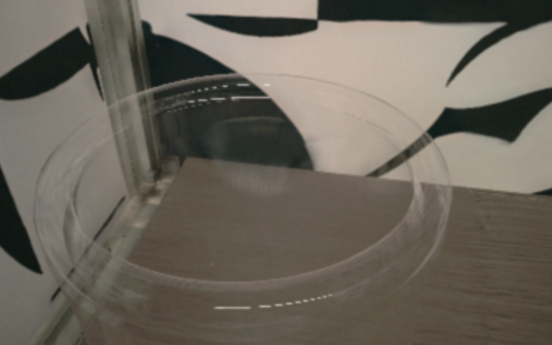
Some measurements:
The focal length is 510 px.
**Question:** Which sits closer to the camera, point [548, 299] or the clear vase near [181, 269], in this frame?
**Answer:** The clear vase near [181, 269].

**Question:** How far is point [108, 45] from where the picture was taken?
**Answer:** 40.6 cm.

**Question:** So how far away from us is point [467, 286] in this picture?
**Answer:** 32.1 cm.

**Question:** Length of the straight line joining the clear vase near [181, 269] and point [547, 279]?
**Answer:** 28.0 cm.

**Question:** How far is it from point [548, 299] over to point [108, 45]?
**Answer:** 36.1 cm.

